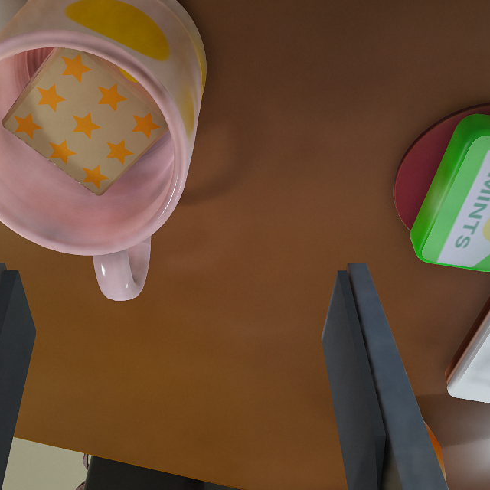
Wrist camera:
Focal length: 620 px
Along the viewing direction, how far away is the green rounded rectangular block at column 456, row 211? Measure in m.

0.328

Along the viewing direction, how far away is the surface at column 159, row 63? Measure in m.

0.232

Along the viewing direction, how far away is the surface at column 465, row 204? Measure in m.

0.325

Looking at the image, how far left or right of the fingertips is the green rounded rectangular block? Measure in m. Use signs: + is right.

0.142

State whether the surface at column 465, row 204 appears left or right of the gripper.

right

